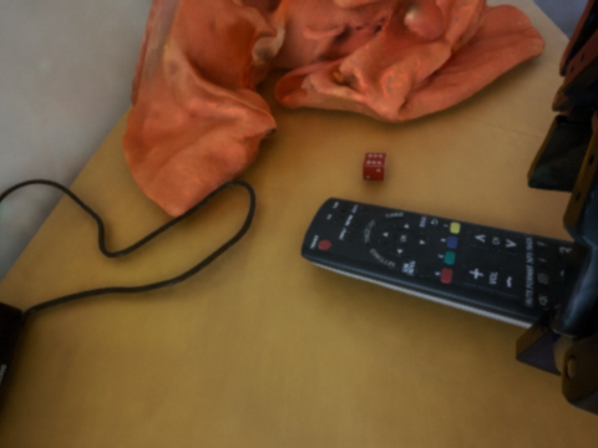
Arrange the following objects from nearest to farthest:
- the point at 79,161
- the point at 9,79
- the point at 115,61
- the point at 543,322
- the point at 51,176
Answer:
1. the point at 543,322
2. the point at 9,79
3. the point at 51,176
4. the point at 79,161
5. the point at 115,61

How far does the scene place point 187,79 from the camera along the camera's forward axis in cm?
25.7

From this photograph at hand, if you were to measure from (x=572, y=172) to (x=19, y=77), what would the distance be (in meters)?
0.43

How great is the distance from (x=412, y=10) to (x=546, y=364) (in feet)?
0.95

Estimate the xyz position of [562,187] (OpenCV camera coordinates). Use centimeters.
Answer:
(12.6, -1.8, 16.6)

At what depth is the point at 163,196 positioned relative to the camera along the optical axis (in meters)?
0.24

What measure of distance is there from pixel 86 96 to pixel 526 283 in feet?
1.51

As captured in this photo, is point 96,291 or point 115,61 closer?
point 96,291

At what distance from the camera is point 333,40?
12.49 inches

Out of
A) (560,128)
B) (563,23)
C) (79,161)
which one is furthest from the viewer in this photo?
(563,23)

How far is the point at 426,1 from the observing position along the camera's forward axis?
0.909ft

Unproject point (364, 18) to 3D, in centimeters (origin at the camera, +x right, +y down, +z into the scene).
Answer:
(5.6, -18.1, 28.9)

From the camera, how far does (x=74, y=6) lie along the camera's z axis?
1.186 ft

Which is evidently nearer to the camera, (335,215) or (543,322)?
(543,322)

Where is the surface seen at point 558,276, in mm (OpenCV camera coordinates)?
(114, 23, 152)

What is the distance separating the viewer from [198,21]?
0.25m

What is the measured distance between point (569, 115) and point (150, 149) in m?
0.29

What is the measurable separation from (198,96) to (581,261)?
0.26 metres

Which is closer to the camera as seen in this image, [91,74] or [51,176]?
[51,176]

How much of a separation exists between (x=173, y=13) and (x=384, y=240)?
23.8 cm

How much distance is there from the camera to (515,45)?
0.29 meters

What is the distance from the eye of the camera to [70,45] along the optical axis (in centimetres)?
35.4

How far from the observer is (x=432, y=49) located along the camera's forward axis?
27.5cm
